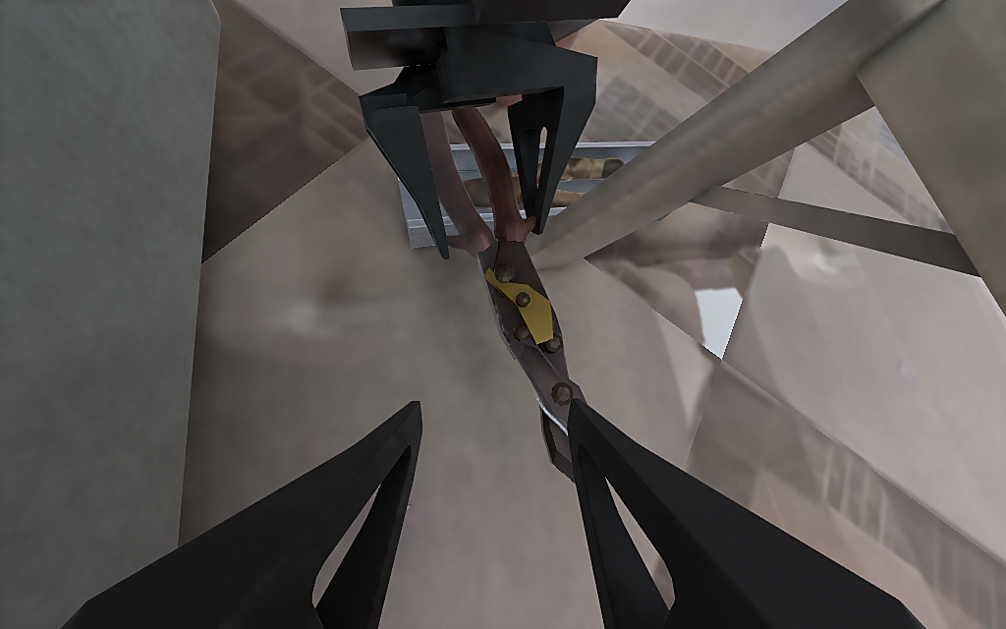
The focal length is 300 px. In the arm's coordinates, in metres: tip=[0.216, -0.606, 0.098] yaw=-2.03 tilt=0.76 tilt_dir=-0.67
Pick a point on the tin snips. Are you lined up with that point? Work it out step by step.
Tin snips: pixel (519, 307)
Spot straight below the gripper: (461, 410)
Offset right in the picture ~ 0.019 m
Offset up in the picture ~ 0.054 m
Picture right, in the arm's axes = (cos(yaw), sin(yaw)) = (cos(-2.03), sin(-2.03)) = (-0.443, -0.896)
Picture up, in the arm's axes = (-sin(yaw), cos(yaw)) = (0.896, -0.443)
Move = offset right * picture right + offset up * picture up = 0.019 * (-0.443, -0.896) + 0.054 * (0.896, -0.443) = (0.040, -0.041) m
Goal = tip + move = (0.216, -0.606) + (0.040, -0.041) = (0.256, -0.647) m
Distance to move = sqrt(0.040**2 + (-0.041)**2) = 0.057 m
Lined up (within 0.02 m)? 0.057 >= 0.02, so no
